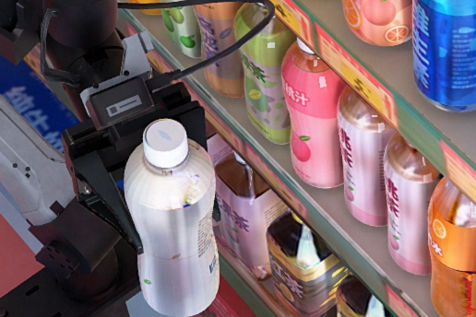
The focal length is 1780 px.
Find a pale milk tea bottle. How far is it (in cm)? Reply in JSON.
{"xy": [169, 272], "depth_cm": 134.1}
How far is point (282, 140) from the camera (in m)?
1.70
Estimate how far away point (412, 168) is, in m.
1.49
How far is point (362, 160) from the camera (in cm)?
155.9
